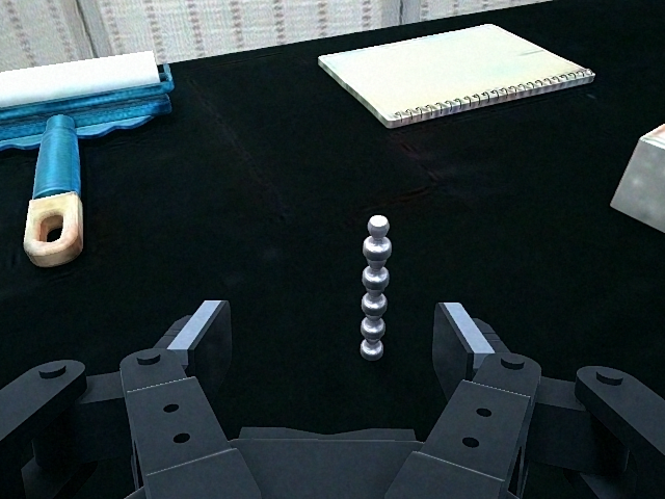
For this image, determine the depth of the beaded rod at (379,246).
=> Measured from the camera, the beaded rod at (379,246) is 17.8 centimetres away.
For this image, determine the depth of the surface at (3,82).
=> Measured from the camera, the surface at (3,82) is 36.8 centimetres away.
For this image, determine the depth of the surface at (71,42).
=> Measured from the camera, the surface at (71,42) is 79.1 centimetres away.
For this image, determine the depth of the lint roller at (124,84).
=> Measured from the camera, the lint roller at (124,84) is 38.8 centimetres away.
